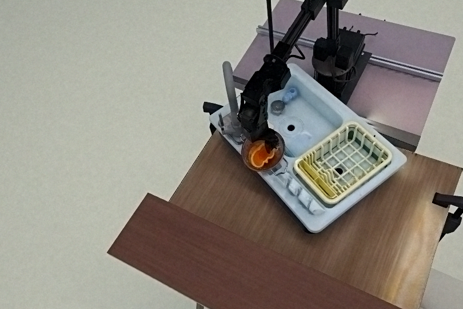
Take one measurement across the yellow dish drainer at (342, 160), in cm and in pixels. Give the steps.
Real size ≈ 13.2 cm
Edges: (325, 138), (360, 184)
Size in pixels = √((360 − 325)² + (184 − 138)²) = 58 px
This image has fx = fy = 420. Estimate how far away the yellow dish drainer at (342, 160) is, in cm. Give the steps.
Depth = focal length × real size / size in pixels = 420 × 13.2 / 58 = 95.6 cm
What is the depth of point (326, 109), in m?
1.031
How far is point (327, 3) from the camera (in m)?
0.823
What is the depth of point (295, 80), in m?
1.080
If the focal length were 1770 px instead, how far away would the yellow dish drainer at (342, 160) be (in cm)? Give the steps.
Depth = focal length × real size / size in pixels = 1770 × 13.2 / 58 = 402.8 cm
